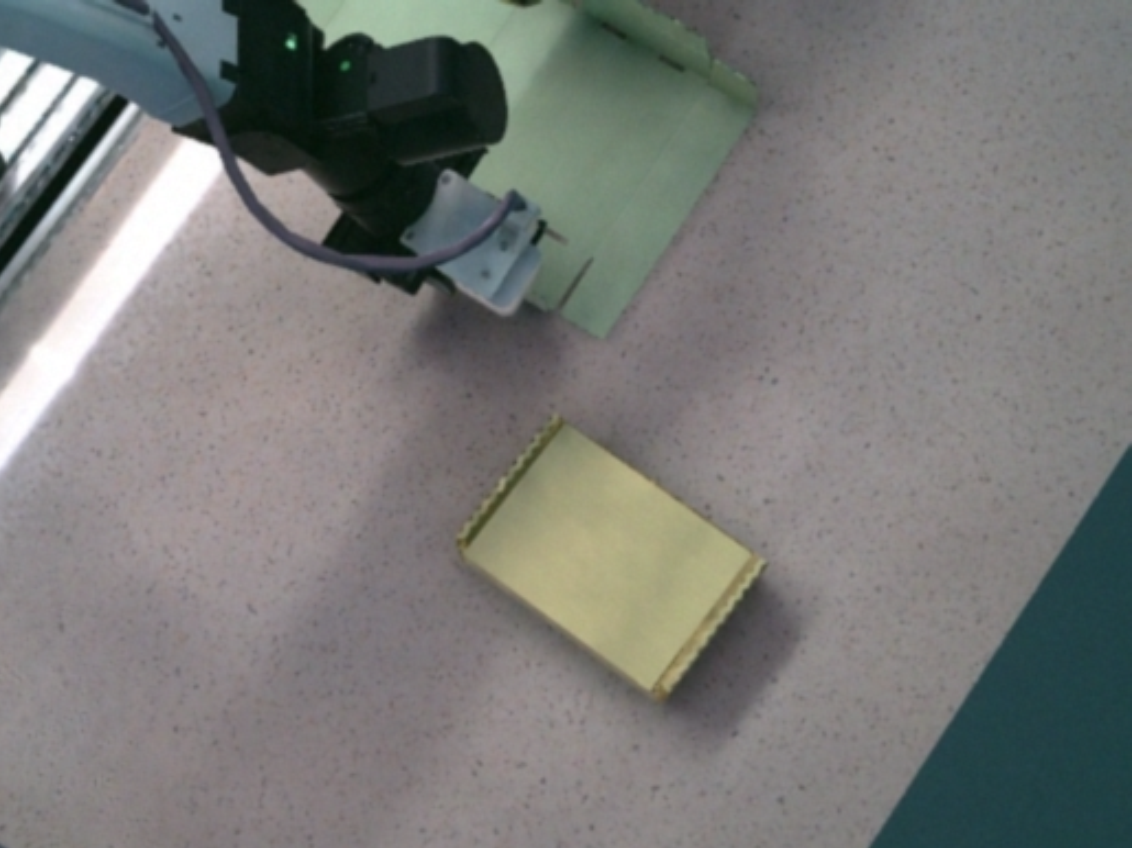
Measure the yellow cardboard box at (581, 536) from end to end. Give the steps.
Physical span ≈ 15.7 cm
Endpoints: (501, 478), (714, 634)
Span in pixels = √((714 - 501)² + (634 - 478)²) = 264 px
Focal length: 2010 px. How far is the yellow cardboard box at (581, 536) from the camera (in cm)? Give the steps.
Depth = focal length × physical span / span in pixels = 2010 × 15.7 / 264 = 119.5 cm
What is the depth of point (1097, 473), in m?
1.225
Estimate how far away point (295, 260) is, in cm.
131.0
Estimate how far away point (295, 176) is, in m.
1.327
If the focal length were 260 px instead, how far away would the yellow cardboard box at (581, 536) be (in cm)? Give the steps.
Depth = focal length × physical span / span in pixels = 260 × 15.7 / 264 = 15.5 cm
